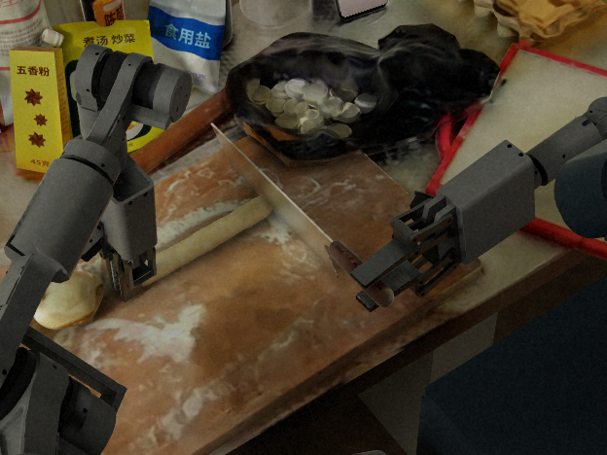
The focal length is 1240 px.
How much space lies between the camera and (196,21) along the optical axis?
1.555 metres

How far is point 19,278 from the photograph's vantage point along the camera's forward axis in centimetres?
96.4

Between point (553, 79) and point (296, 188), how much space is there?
1.235 feet

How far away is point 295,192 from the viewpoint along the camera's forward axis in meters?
1.449

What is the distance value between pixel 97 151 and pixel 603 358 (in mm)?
477

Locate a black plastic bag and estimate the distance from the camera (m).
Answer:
(415, 98), 1.472 m

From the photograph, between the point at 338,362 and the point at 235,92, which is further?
the point at 235,92

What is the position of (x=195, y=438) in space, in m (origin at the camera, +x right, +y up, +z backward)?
(-0.108, -0.211, -1.240)

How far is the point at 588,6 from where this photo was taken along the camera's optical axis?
5.291 feet

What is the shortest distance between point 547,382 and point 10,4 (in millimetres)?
936

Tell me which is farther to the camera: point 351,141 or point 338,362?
point 351,141

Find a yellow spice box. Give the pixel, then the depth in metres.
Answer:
(36, 69), 1.450 metres

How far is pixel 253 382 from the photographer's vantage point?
50.44 inches

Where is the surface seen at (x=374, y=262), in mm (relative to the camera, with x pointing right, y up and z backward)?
(69, -35, -1221)

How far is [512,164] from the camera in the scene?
124.1 cm

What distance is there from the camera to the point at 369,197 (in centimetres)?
144.1

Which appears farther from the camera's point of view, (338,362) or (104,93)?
(338,362)

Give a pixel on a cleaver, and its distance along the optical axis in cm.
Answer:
(249,173), 140.4 cm

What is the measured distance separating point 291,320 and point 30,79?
42.8cm

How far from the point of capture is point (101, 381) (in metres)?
0.998
